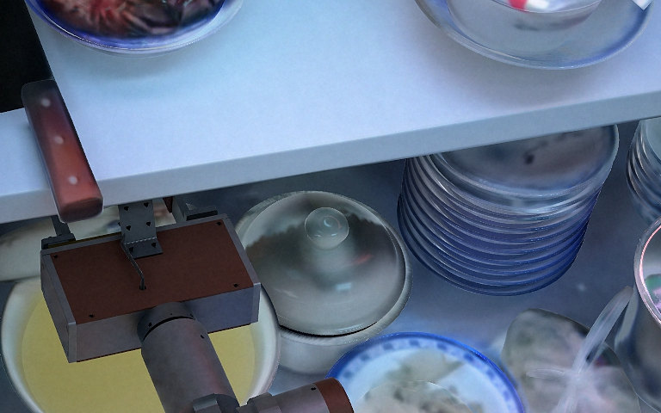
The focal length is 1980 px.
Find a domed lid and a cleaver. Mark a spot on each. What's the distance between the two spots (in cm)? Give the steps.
Domed lid: pixel (311, 252), depth ≈ 166.0 cm
Cleaver: pixel (32, 74), depth ≈ 152.2 cm
Difference in the image plane ≈ 25.6 cm
Depth difference = 166.0 − 152.2 = 13.8 cm
Total distance = √(difference in the image plane² + depth difference²) = √(25.6² + 13.8²) = 29.1 cm
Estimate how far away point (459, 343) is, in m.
1.71
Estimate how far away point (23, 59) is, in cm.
153.1
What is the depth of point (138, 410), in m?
1.57
